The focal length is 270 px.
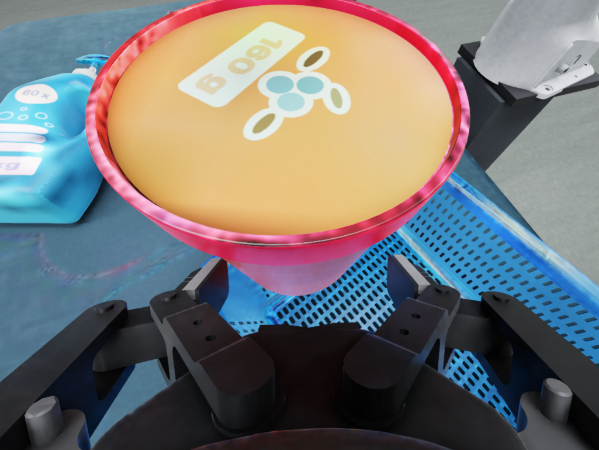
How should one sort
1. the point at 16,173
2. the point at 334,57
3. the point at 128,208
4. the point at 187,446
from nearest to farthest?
the point at 187,446
the point at 334,57
the point at 16,173
the point at 128,208

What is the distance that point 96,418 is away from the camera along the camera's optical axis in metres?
0.085

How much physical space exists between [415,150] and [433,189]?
0.017m

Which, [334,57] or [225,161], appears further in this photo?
[334,57]

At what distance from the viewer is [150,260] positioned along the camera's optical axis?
34.0 cm

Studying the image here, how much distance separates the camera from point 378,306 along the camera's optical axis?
1.005 feet

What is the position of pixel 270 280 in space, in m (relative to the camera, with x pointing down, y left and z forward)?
(0.024, 0.012, 0.122)

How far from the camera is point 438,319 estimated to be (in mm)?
76

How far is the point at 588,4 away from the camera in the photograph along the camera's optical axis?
0.334 m

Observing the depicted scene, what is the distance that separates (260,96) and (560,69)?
60.2cm

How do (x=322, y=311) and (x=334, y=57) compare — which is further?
(x=322, y=311)

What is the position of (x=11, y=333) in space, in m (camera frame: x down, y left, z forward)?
(0.108, 0.289, 0.311)

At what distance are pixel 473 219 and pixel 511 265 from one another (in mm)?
121

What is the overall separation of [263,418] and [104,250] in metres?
0.366

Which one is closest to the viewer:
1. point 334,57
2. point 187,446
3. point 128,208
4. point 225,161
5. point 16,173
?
point 187,446

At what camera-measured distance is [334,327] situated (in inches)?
3.41

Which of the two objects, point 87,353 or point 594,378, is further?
point 87,353

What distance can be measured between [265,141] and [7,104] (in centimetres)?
45.6

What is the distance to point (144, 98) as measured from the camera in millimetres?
86

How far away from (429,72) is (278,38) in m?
0.058

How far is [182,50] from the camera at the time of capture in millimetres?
97

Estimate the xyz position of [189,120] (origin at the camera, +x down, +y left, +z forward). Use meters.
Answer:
(-0.031, 0.032, 0.082)

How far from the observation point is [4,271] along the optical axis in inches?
13.40
